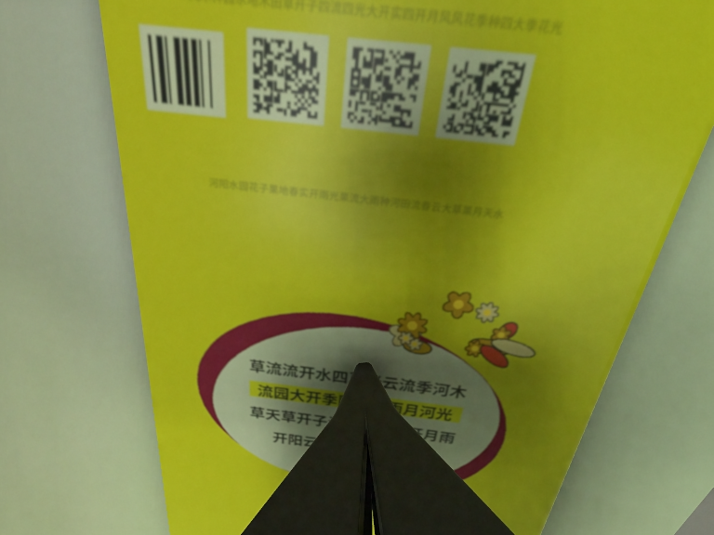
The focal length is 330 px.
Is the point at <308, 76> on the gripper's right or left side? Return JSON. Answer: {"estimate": "left"}
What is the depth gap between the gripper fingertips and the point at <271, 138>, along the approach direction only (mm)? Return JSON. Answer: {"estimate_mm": 12}
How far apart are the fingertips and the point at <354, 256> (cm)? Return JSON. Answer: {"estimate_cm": 4.4}
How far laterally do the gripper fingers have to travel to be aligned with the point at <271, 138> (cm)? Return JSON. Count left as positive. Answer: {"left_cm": 2.6}
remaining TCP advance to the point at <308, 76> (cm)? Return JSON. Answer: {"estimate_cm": 1.3}
